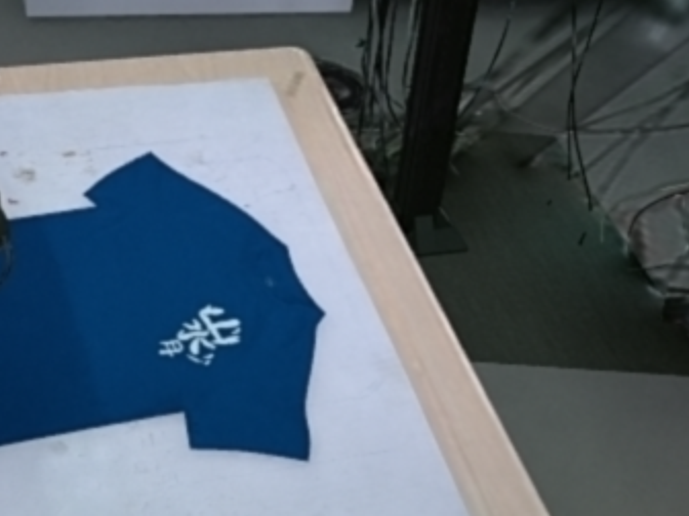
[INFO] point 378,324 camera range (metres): 1.33
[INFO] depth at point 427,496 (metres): 1.16
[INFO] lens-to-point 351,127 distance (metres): 2.84
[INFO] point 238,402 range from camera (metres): 1.21
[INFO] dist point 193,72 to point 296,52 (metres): 0.16
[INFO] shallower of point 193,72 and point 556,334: point 193,72
